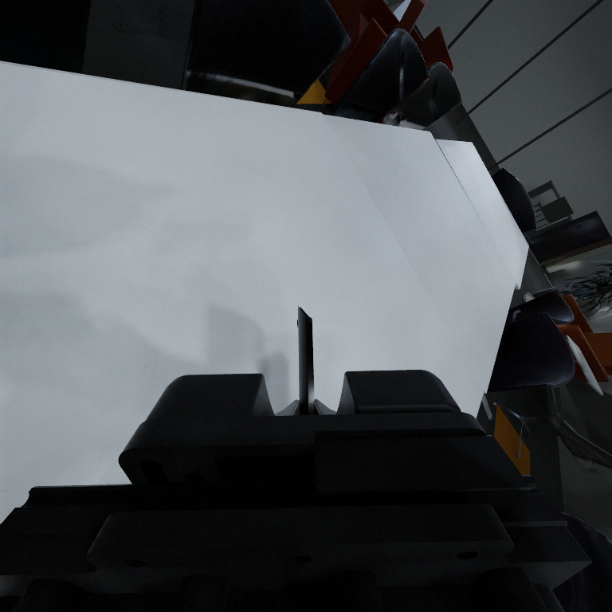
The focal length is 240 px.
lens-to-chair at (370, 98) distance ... 121.7 cm.
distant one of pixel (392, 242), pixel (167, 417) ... Pixel (392, 242).
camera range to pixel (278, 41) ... 64.3 cm.
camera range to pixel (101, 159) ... 26.1 cm.
